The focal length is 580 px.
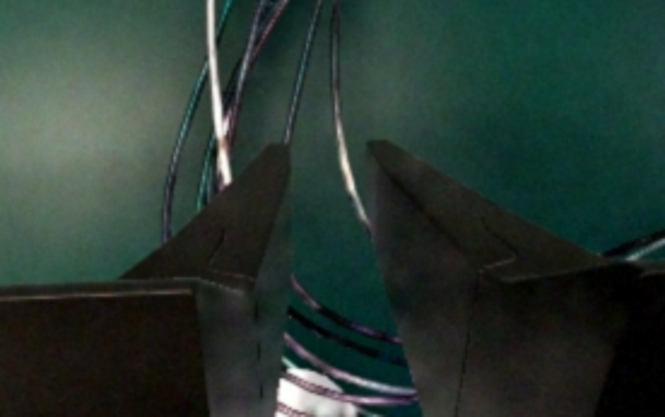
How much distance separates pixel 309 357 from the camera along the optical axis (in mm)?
158

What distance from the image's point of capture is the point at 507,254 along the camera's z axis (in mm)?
67

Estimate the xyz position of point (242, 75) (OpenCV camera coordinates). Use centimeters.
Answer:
(-2.2, -3.2, 13.7)

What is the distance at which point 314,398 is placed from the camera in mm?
160

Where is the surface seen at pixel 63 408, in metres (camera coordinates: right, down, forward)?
(-0.019, 0.014, 0.042)

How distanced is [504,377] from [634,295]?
0.024 m

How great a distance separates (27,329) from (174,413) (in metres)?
0.012

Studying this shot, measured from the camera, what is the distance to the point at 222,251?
6.7cm

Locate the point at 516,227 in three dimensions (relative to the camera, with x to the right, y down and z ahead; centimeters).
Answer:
(2.3, 0.2, 7.4)

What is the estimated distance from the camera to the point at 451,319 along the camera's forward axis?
0.074 m

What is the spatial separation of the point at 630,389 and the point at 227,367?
0.102 ft

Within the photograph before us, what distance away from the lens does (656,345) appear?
4.4 centimetres

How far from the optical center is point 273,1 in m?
0.141

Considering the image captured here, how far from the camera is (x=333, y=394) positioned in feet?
0.508

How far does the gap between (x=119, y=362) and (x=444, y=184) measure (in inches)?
2.29

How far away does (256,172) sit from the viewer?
0.303 feet

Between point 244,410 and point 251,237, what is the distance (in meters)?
0.020
